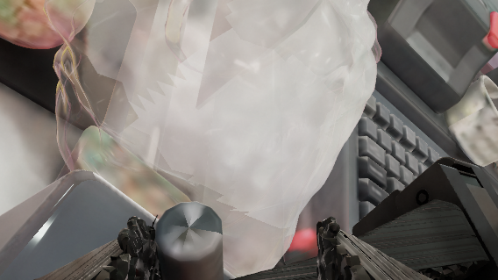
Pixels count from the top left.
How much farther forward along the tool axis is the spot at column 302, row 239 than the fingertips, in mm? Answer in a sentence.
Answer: Measured along the approach axis, the fingertips are short of the spot at column 302, row 239 by 234 mm.
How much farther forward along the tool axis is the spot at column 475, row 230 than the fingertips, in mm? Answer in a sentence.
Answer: Measured along the approach axis, the fingertips are short of the spot at column 475, row 230 by 39 mm.
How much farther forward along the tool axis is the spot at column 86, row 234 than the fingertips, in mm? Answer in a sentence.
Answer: Measured along the approach axis, the fingertips are short of the spot at column 86, row 234 by 91 mm.
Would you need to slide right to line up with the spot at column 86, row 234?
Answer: No
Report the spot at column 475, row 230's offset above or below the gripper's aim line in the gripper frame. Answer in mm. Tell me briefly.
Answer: It's 19 mm down in the gripper's frame.
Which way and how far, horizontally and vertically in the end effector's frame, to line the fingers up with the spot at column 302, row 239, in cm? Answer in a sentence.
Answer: Move the gripper 4.0 cm to the right and 15.1 cm down.
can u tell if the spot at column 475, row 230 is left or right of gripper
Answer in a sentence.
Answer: In this image, the spot at column 475, row 230 sits on the gripper's right.
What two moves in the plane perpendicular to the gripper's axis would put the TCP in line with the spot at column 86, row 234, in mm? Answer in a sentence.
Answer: It's 60 mm to the left and 54 mm down in the gripper's frame.
